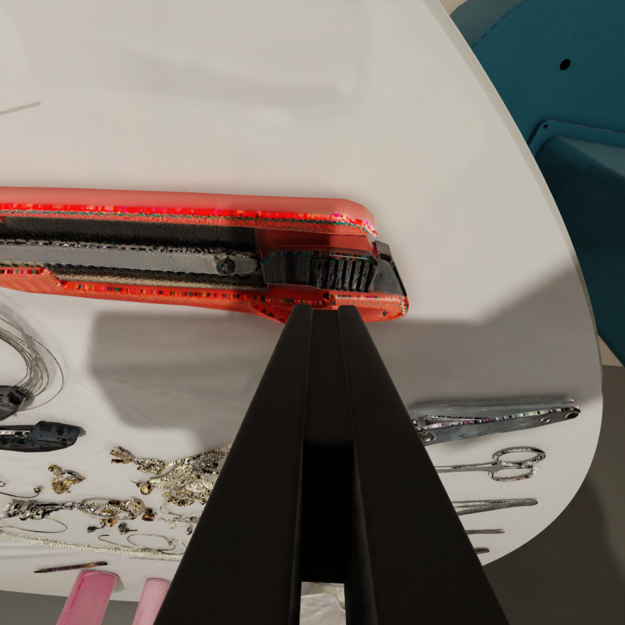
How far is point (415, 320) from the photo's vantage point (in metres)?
0.129

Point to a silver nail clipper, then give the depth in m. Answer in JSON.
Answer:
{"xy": [458, 420], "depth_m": 0.165}

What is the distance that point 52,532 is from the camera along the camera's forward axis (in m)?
0.342

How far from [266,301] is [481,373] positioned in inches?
4.04

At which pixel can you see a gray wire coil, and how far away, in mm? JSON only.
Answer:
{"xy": [17, 348], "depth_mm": 137}

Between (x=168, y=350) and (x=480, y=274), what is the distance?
0.124 meters

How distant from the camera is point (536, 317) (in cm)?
12.5

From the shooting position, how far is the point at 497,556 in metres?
0.357

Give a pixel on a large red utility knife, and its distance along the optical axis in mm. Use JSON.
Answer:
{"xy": [134, 251], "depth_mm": 98}

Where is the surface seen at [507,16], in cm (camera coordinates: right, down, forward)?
(25.2, -38.2, 43.9)

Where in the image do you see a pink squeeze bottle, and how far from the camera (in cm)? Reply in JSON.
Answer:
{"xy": [75, 608], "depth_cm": 43.8}

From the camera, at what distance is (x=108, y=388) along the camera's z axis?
0.544 ft

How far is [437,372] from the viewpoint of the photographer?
5.88 inches

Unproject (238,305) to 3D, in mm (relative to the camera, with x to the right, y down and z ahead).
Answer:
(-24, -2, 108)

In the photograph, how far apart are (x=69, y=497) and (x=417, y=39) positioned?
0.363 metres

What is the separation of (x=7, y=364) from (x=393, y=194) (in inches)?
7.17

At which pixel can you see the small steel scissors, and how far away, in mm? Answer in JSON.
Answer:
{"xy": [493, 466], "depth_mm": 206}

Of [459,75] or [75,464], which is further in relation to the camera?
[75,464]

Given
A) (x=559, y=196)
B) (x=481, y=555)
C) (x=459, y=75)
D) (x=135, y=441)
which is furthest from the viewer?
(x=559, y=196)

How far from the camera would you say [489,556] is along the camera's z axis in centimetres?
36.0

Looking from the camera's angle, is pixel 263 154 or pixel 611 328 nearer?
pixel 263 154

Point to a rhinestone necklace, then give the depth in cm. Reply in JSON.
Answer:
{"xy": [133, 552], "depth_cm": 38.2}

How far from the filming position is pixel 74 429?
0.190m
